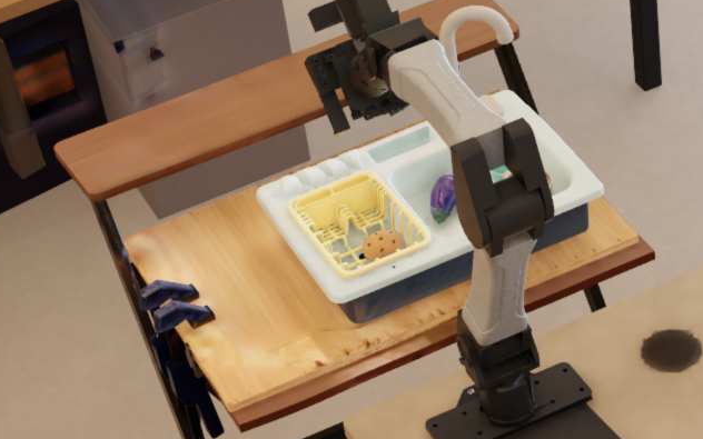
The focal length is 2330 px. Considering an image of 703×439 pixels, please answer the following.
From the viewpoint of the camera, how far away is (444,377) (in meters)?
2.928

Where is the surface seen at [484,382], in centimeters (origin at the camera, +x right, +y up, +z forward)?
(15.8, -19.4, 278.0)

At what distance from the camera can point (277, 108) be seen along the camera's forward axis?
10.541ft

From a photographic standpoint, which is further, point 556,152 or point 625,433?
point 556,152

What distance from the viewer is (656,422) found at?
282.2cm

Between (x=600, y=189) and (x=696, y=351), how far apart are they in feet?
0.826

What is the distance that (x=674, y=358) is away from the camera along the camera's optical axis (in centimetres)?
290.2

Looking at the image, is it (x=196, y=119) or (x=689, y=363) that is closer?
(x=689, y=363)

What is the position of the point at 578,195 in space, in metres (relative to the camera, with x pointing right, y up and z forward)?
(0.292, 0.032, 3.007)

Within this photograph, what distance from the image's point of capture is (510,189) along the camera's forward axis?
2.558 metres

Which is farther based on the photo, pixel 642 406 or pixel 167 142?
pixel 167 142

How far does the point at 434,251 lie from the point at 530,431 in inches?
10.85

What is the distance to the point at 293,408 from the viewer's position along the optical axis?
2918mm

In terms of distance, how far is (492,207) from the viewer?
254.6 cm

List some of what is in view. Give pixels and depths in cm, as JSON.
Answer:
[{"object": "yellow dish rack", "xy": [320, 215], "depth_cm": 306.4}, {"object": "faucet spout", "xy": [497, 25], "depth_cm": 304.1}]

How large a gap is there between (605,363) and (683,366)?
0.095 metres

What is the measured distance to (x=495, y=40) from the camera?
3.270 m

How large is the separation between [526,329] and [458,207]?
0.246 m
